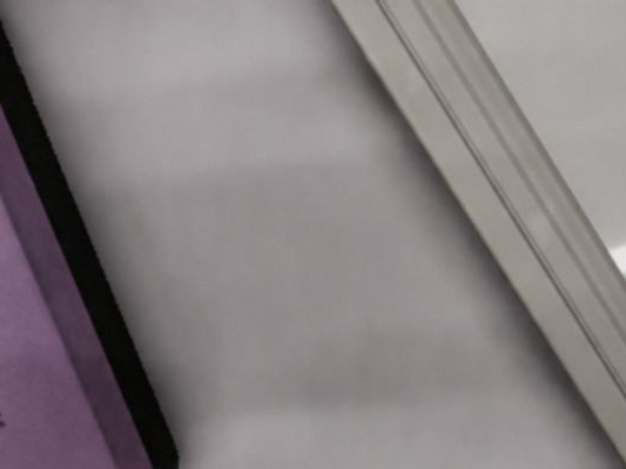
What's the depth to the spot at pixel [551, 170]? ~131 mm
If you stretched a string from the spot at pixel [551, 170] straight to the spot at pixel [206, 376], how long would it be? ~77 mm
Report the depth value at the spot at pixel [203, 116]. ~144 mm
distance camera the spot at pixel [246, 1] ~140 mm
dist the spot at pixel [442, 466] to the spot at pixel [246, 1]? ~98 mm
